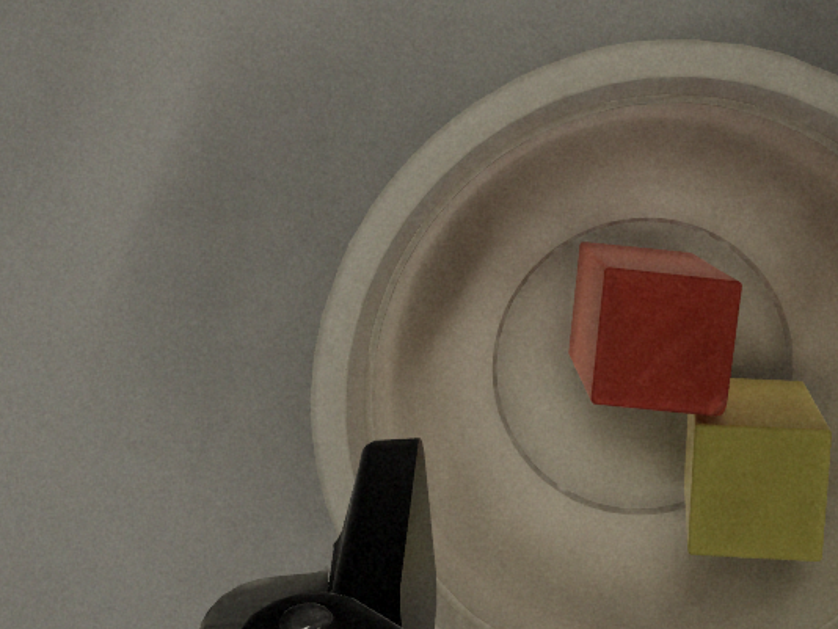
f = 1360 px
Does the end effector have to travel left to line up with the yellow block at (782, 479)? No
Quick sanity check: is the red block at (631, 298) closer than 7.5 cm to the end effector tips? No
Robot self-check: advance 4.7 cm in gripper direction; still short of the yellow block at (782, 479)? Yes
aligned with the surface at (253, 361) within 5 cm? No
How much up or down, in gripper terms, separates the jaws' aim from the yellow block at (782, 479)? In cm, please. 5.5 cm down
